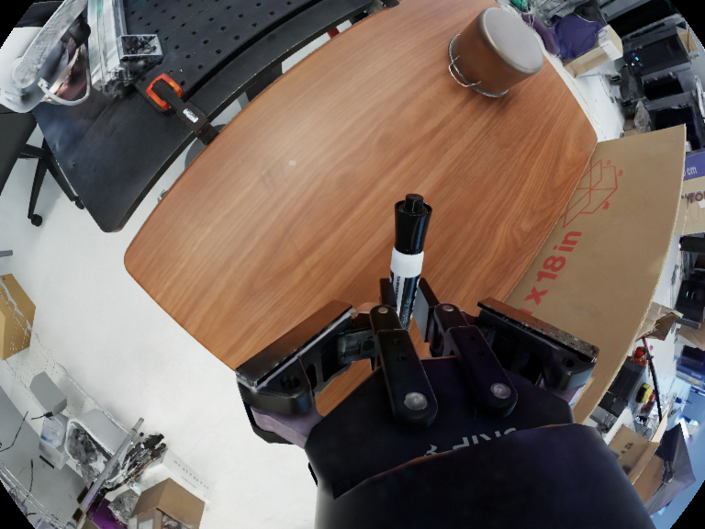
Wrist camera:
The metal container at <490, 39> from the surface at <551, 203>, distance?
Answer: 8.5in
Give me the direct distance from the surface at <274, 168> to the surface at <496, 166>.
Answer: 9.4in
How distant is the surface at <468, 351> from the surface at <419, 2>?
Answer: 15.3in
Can you tell me whether the surface at <551, 203> or the metal container at <490, 39> is closer to the camera?
Answer: The metal container at <490, 39>
Between the surface at <280, 40> and the surface at <215, 278>, what's the distance?
Answer: 10.4in
Range to the surface at <419, 2>?
Answer: 9.5in
Which is further into the scene, the surface at <215, 278> or the surface at <468, 351>?
Answer: The surface at <215, 278>
